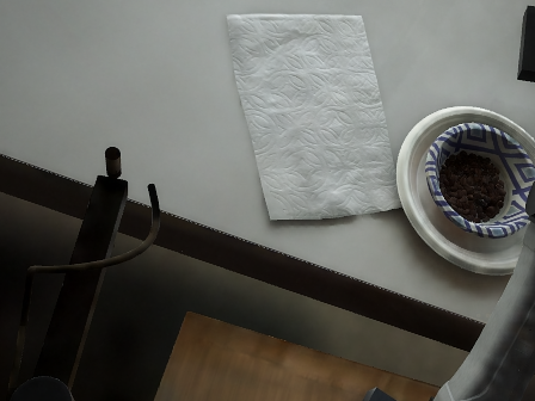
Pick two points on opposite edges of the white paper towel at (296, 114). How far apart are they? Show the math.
Real size ~ 17.6 cm
Opposite edges: (247, 124), (380, 97)
Apparent size = sqrt((380 - 247)**2 + (124 - 97)**2) = 136 px
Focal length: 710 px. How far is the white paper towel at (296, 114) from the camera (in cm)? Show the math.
Depth = focal length * real size / apparent size = 710 * 17.6 / 136 = 91.9 cm
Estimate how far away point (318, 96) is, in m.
0.880
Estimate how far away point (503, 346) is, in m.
0.624
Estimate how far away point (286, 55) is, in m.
0.892
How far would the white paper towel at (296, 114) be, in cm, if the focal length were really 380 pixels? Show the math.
Depth = focal length * real size / apparent size = 380 * 17.6 / 136 = 49.2 cm
